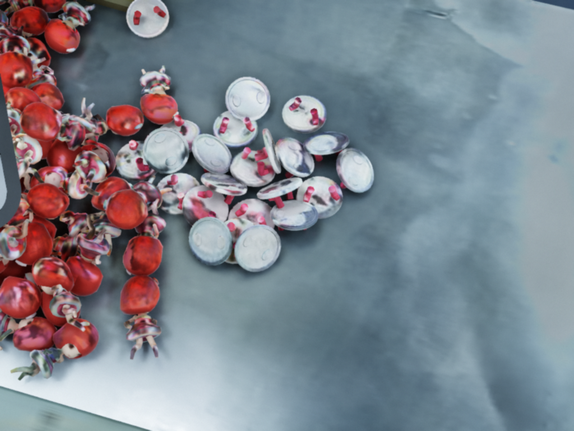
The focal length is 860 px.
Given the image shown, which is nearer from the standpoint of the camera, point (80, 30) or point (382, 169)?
point (382, 169)

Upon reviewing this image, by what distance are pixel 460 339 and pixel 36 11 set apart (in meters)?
0.302

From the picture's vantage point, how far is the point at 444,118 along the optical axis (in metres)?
0.498

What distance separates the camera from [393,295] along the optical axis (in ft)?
1.467

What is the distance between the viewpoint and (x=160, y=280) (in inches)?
17.64

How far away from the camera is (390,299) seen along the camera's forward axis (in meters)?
0.446

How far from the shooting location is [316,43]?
521mm

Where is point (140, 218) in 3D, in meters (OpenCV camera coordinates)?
(-0.075, 0.002, 0.443)

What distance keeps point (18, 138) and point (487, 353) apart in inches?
10.28

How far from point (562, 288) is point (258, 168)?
173 mm

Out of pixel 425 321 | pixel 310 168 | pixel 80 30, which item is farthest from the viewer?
pixel 80 30

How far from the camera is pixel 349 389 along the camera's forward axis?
42.4 centimetres

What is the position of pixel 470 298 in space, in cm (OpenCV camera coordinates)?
(9.5, 4.3, 44.7)

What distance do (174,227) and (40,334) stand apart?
91 millimetres

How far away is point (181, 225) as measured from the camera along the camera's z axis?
46.3 cm

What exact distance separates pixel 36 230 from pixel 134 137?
0.091 metres

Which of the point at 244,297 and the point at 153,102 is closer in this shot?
the point at 244,297

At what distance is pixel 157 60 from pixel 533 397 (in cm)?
28.3

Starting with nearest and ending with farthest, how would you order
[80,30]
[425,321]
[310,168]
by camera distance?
[425,321] < [310,168] < [80,30]

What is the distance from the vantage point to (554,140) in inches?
19.42

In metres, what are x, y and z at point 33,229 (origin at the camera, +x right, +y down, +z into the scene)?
(-0.123, 0.007, 0.421)

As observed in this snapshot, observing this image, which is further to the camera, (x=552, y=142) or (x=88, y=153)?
(x=552, y=142)

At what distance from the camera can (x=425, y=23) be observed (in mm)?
530
